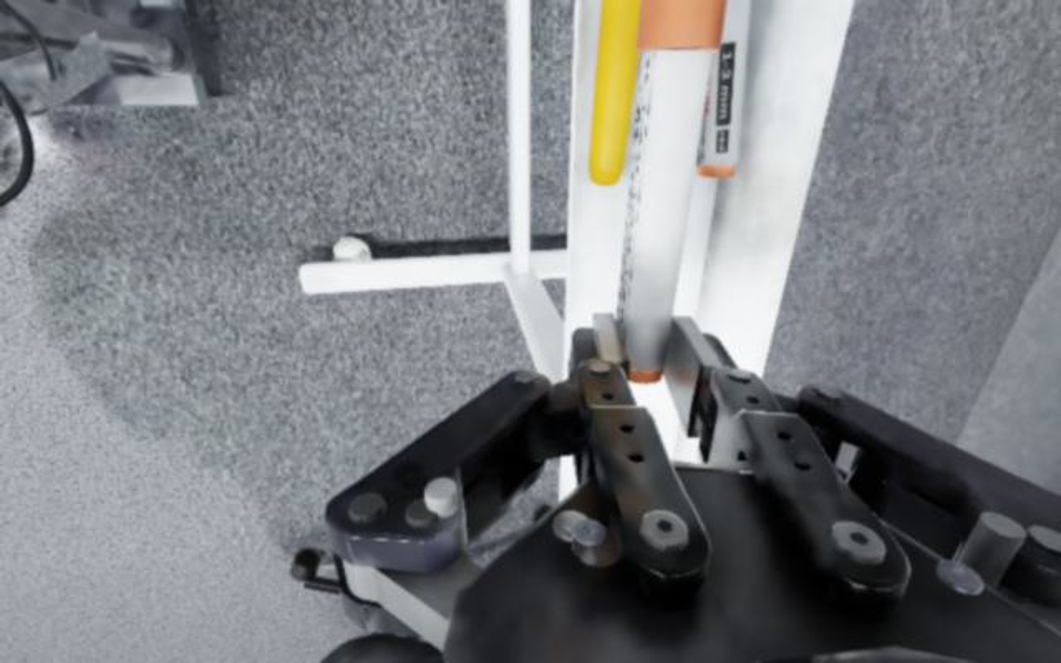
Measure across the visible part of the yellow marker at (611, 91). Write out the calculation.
True span ≈ 1.4 cm
Edges: (593, 90), (634, 94)
Apparent span = √((634 - 593)² + (94 - 90)²) = 41 px
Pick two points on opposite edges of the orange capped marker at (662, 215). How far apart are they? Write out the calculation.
True span ≈ 1.7 cm
Edges: (626, 210), (687, 219)
Apparent span = √((687 - 626)² + (219 - 210)²) = 62 px
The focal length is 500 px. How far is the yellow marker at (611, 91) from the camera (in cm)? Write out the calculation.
Distance = focal length · true span / apparent span = 500 · 1.4 / 41 = 17.1 cm
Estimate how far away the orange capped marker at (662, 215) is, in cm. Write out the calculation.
Distance = focal length · true span / apparent span = 500 · 1.7 / 62 = 13.7 cm
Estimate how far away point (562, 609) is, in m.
0.067
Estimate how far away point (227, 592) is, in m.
1.286
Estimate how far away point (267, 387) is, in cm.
105.7
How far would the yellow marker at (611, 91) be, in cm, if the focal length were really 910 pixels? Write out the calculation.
Distance = focal length · true span / apparent span = 910 · 1.4 / 41 = 31.1 cm
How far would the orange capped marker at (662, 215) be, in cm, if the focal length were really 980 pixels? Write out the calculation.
Distance = focal length · true span / apparent span = 980 · 1.7 / 62 = 26.9 cm
